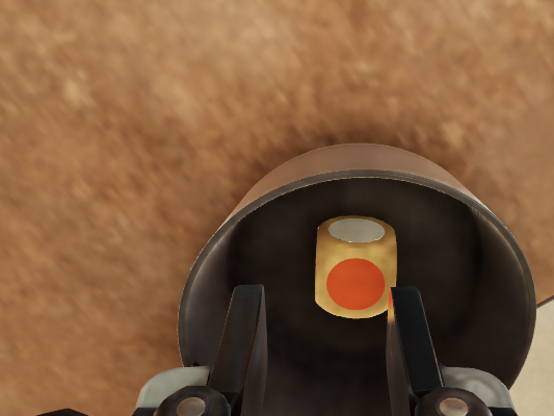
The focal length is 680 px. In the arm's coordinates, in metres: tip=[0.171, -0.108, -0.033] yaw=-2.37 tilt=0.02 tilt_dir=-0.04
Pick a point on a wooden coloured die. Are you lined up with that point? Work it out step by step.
Wooden coloured die: pixel (349, 262)
Spot straight below the gripper: (328, 276)
Gap right in the image: about 0.006 m
Gap up in the image: about 0.004 m
Image right, in the arm's axes = (cos(yaw), sin(yaw)) = (cos(-2.37), sin(-2.37)) = (-0.717, -0.697)
Image up, in the arm's axes = (-sin(yaw), cos(yaw)) = (0.697, -0.717)
Move = gap right * image right + gap up * image up = 0.006 * (-0.717, -0.697) + 0.004 * (0.697, -0.717) = (-0.002, -0.007) m
Goal = tip + move = (0.171, -0.108) + (-0.002, -0.007) = (0.169, -0.115) m
Length of the move = sqrt((-0.002)^2 + (-0.007)^2) = 0.007 m
Lined up (within 0.02 m)? 0.007 < 0.02, so yes
